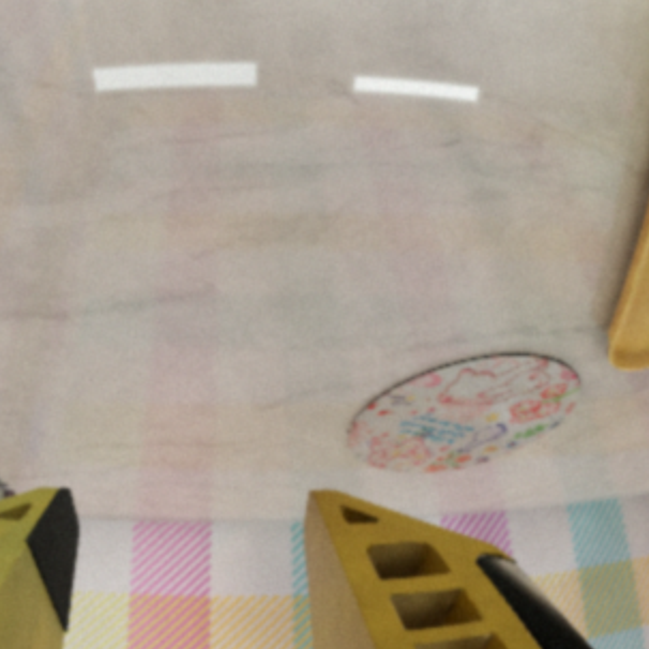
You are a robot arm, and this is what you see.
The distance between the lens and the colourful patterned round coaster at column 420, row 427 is 41.3 cm.
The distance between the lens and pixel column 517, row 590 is 6.9 cm.
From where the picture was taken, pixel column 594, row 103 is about 20.5 cm away.
